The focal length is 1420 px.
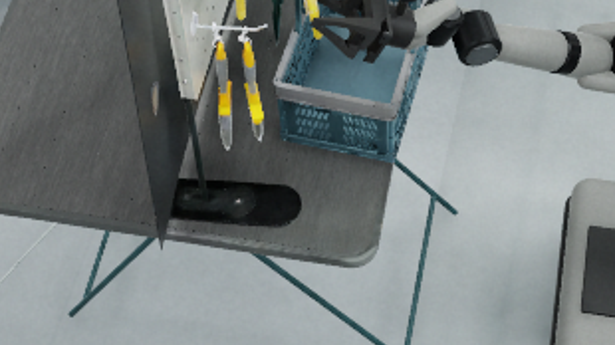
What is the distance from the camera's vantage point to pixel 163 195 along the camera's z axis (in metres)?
2.195

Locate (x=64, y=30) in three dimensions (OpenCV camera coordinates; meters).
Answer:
(-0.429, -0.250, 2.505)

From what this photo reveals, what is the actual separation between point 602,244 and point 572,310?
0.158 metres

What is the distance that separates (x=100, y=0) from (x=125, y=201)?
0.439 meters

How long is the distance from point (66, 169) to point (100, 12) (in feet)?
1.115

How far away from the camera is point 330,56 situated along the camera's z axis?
2.445 metres

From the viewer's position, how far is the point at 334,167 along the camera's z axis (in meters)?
2.317

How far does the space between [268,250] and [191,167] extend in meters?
0.205

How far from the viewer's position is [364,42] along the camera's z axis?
1892 millimetres

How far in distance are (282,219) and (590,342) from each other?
764mm

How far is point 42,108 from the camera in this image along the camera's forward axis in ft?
7.900

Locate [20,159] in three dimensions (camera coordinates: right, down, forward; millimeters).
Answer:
(-473, -21, 2348)

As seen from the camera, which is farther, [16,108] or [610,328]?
[610,328]

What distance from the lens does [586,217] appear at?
9.369 feet

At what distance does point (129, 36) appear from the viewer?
1822 mm

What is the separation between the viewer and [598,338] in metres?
2.699

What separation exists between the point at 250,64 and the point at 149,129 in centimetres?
17.3

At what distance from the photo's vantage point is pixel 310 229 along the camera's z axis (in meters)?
2.251

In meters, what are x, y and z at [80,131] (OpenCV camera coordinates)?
(-0.380, -0.068, 2.377)
